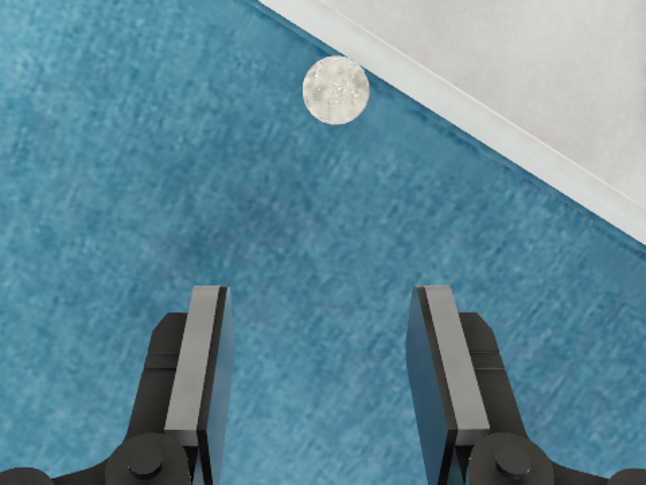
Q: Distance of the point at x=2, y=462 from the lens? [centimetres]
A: 35.7 cm
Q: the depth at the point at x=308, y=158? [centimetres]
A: 29.1 cm
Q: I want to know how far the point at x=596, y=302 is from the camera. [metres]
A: 0.290 m
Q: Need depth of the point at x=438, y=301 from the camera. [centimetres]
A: 13.8 cm
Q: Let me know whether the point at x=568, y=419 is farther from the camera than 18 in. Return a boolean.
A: false
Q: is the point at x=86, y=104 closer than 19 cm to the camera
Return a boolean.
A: false
